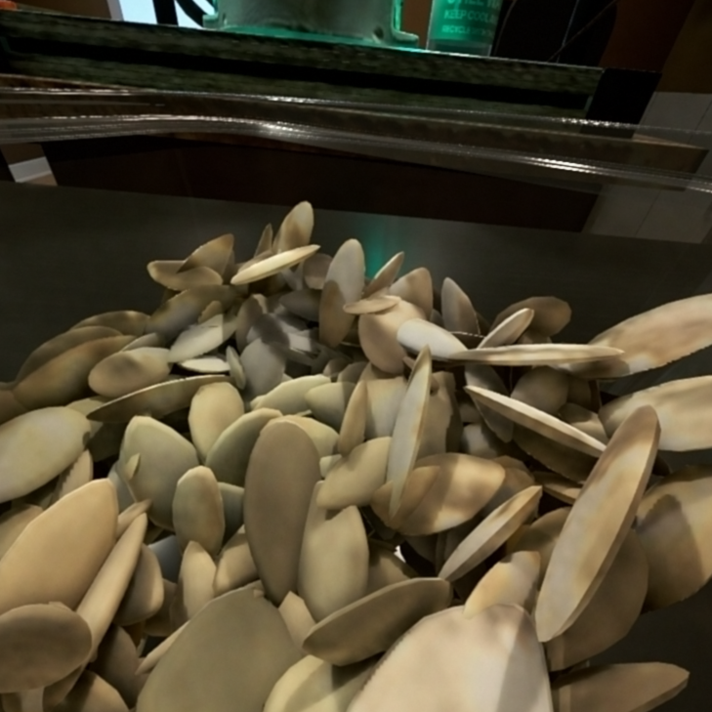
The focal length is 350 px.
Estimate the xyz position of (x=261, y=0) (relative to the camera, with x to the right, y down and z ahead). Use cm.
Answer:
(-6.7, -25.0, 25.1)

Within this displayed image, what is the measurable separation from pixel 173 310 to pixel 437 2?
0.422 m

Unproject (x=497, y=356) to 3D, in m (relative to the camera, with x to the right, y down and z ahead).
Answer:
(0.023, 0.000, 0.056)

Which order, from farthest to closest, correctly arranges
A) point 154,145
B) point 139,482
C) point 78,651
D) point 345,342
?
point 154,145, point 345,342, point 139,482, point 78,651

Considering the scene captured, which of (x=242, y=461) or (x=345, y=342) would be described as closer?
(x=242, y=461)

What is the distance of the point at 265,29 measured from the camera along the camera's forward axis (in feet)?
0.861

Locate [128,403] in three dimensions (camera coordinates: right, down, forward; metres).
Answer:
(-0.038, 0.008, 0.058)

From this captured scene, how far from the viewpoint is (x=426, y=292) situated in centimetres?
7.6

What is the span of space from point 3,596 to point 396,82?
0.324 metres

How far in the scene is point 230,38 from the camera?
9.78 inches

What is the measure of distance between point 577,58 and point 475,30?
1.014 feet

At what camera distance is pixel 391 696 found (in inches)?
1.11

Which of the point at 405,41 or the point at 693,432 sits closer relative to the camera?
the point at 693,432

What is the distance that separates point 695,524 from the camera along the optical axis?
0.036 m

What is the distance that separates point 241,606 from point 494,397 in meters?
0.040

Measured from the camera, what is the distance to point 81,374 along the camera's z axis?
0.206 feet

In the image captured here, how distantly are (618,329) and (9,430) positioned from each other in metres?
0.101

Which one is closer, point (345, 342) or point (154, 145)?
point (345, 342)

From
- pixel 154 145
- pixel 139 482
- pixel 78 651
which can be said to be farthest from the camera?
pixel 154 145

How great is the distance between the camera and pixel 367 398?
6.1 centimetres

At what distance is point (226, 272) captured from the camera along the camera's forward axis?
97 millimetres

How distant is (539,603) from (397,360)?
0.133 feet

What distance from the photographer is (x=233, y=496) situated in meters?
0.055
